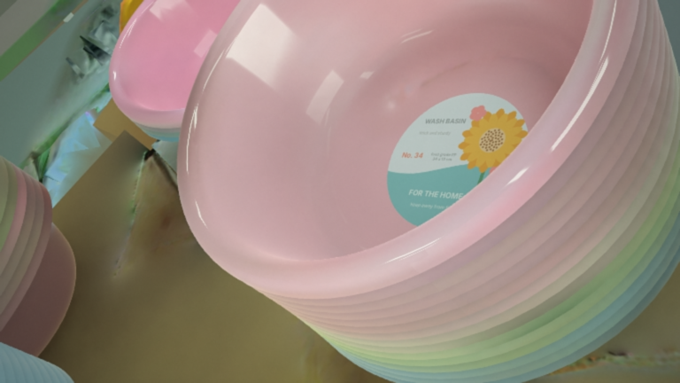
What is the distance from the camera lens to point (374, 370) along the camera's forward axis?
51.4 cm

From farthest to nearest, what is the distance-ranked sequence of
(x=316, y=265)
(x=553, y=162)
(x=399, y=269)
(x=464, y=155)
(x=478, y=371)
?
1. (x=464, y=155)
2. (x=478, y=371)
3. (x=316, y=265)
4. (x=399, y=269)
5. (x=553, y=162)

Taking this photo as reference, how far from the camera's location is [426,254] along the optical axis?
1.137 ft

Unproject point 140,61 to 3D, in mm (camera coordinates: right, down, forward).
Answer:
(-307, -199, 1017)

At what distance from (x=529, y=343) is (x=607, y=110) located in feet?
0.545

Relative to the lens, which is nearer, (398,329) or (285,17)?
(398,329)

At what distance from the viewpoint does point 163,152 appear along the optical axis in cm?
112.7

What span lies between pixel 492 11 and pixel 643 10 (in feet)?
0.752

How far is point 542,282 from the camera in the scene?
1.271 feet

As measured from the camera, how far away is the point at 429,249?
1.132 feet

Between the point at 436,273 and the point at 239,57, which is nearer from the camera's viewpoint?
the point at 436,273

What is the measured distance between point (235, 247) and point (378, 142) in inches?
8.59

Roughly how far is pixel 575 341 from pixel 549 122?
18.3 cm

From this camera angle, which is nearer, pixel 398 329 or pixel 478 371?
pixel 398 329

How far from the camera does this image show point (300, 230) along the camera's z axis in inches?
21.80

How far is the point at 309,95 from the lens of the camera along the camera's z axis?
0.632 metres

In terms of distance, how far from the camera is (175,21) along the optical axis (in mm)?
1070

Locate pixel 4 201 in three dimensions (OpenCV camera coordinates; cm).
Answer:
(-43.9, 1.3, 86.8)

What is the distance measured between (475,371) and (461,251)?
145 millimetres

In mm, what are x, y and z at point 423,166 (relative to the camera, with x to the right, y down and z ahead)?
(71, -21, 563)

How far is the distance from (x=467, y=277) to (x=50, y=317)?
0.767 metres

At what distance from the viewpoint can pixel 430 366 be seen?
461 mm

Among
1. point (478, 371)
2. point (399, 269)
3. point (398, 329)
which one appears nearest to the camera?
point (399, 269)
